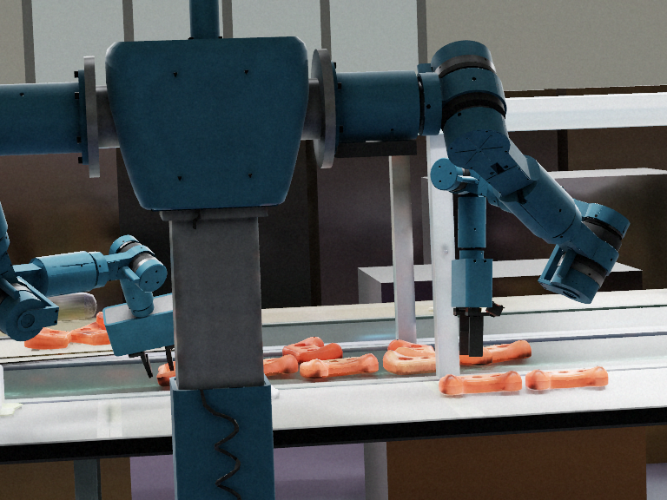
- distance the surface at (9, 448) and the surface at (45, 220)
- Estimated: 201 centimeters.
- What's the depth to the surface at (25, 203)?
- The surface at (25, 203) sits about 480 centimeters away.
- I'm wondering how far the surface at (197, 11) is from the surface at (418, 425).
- The distance is about 75 centimeters.
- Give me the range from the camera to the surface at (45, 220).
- The camera is 481 centimeters from the surface at (45, 220).
